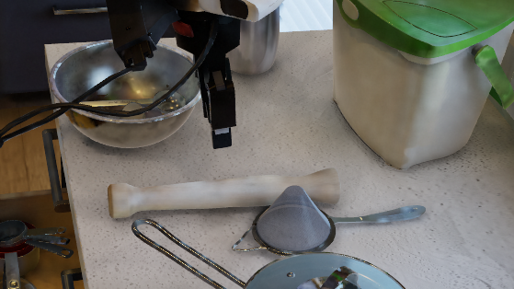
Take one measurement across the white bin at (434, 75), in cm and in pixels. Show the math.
True size: about 23.7 cm
Opposite edges: (333, 54), (506, 47)
Apparent size = sqrt((506 - 333)^2 + (54 - 47)^2) = 173 px
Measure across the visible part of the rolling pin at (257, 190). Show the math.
True size: about 27.7 cm
Opposite edges: (107, 200), (341, 185)
Apparent size = sqrt((341 - 107)^2 + (200 - 185)^2) = 234 px
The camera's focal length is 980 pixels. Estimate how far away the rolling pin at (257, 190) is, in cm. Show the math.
Depth = focal length * true size / apparent size = 980 * 27.7 / 234 = 116.0 cm
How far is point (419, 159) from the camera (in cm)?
128.7
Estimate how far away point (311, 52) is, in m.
1.51
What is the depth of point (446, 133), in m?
1.27
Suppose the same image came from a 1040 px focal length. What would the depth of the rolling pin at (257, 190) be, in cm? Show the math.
Depth = focal length * true size / apparent size = 1040 * 27.7 / 234 = 123.1 cm
